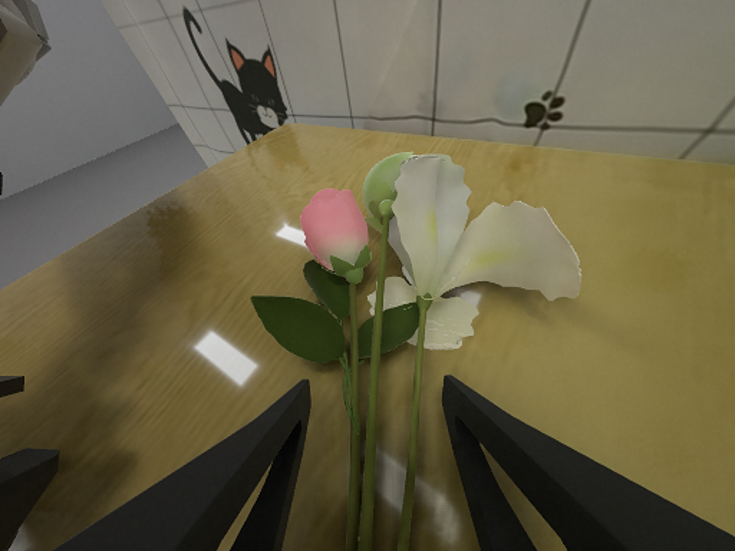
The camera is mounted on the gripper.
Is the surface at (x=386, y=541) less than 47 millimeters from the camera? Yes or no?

no

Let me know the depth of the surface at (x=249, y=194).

274 millimeters

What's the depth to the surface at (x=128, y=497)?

111 millimeters

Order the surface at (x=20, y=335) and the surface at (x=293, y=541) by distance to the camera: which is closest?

the surface at (x=293, y=541)

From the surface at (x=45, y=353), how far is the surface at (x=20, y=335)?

41 millimeters

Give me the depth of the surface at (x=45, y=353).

168 millimeters

